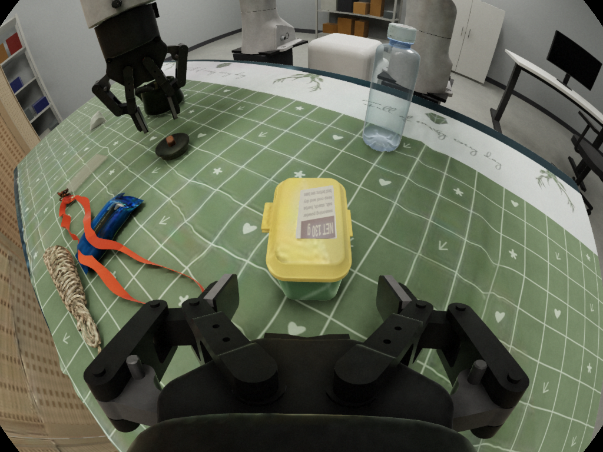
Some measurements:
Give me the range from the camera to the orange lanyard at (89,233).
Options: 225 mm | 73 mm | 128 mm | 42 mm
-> 225 mm
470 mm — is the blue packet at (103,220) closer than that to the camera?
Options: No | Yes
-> Yes
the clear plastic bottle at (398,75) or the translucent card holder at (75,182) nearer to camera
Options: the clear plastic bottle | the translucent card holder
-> the clear plastic bottle
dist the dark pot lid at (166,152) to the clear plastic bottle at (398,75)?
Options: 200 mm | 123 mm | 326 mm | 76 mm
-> 326 mm
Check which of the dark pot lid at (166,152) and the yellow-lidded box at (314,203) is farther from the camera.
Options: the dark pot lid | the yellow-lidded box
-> the dark pot lid
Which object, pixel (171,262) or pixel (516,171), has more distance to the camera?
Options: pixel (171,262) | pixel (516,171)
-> pixel (516,171)
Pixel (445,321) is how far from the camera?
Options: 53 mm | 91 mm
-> 91 mm
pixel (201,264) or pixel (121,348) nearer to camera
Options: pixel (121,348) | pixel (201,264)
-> pixel (121,348)
